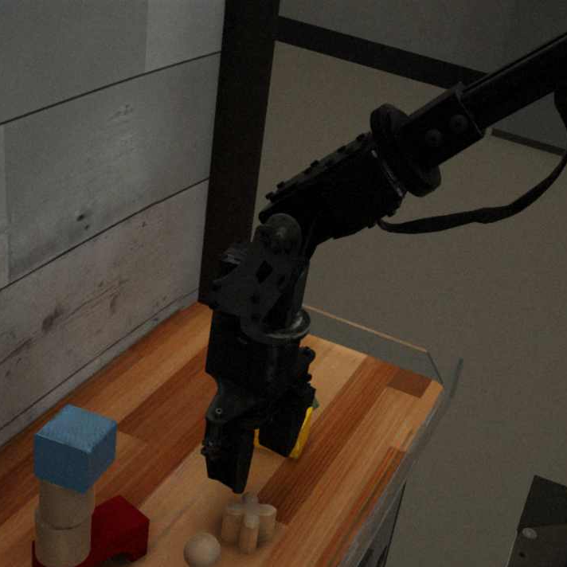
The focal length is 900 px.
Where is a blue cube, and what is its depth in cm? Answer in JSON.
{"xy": [59, 462], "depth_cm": 45.8}
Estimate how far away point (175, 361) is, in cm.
73.4
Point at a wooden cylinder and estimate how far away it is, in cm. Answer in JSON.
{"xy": [75, 508], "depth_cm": 47.7}
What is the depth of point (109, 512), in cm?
53.9
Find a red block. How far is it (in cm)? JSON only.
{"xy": [108, 536], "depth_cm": 52.2}
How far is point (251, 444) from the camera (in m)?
0.53
